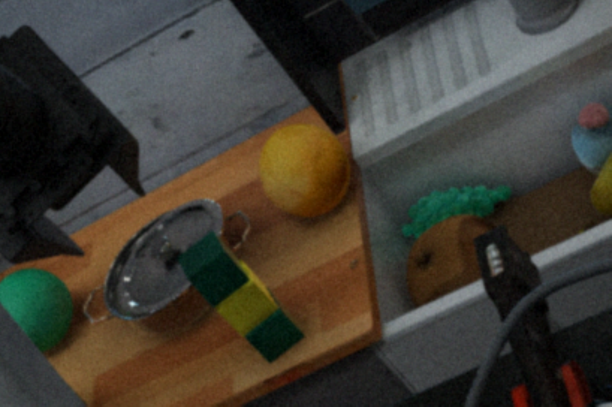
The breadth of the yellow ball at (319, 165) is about 6.2 cm.
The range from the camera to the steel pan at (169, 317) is 101.0 cm.
